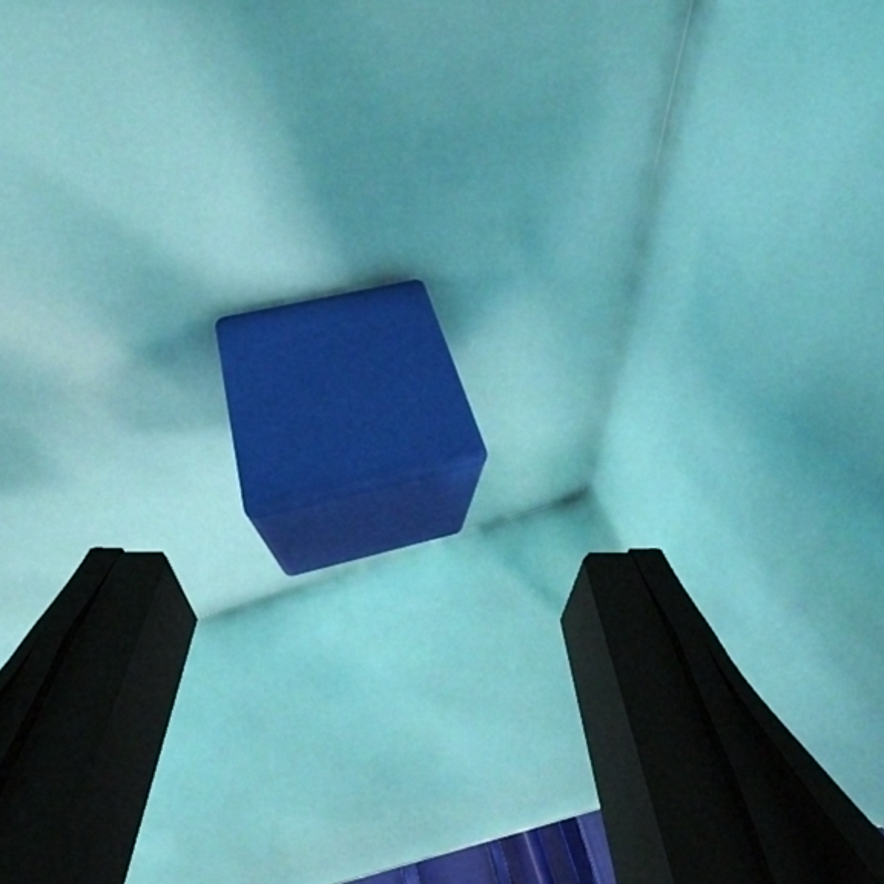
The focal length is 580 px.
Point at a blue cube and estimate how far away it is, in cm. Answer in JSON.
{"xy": [378, 384], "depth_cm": 8.3}
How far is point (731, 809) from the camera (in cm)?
6.8
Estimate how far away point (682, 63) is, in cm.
7.2
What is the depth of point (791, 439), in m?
0.083
